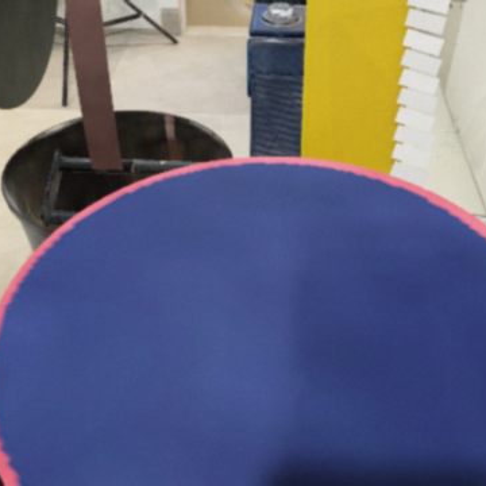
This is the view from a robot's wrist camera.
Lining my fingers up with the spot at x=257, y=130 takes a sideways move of 0.011 meters left.
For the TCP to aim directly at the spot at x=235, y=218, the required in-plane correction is 0.011 meters left and 0.032 meters up.
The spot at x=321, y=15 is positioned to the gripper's right.
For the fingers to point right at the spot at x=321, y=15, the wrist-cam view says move up.
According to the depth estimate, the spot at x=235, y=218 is 0.128 meters from the camera.
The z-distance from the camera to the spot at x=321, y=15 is 0.368 meters.
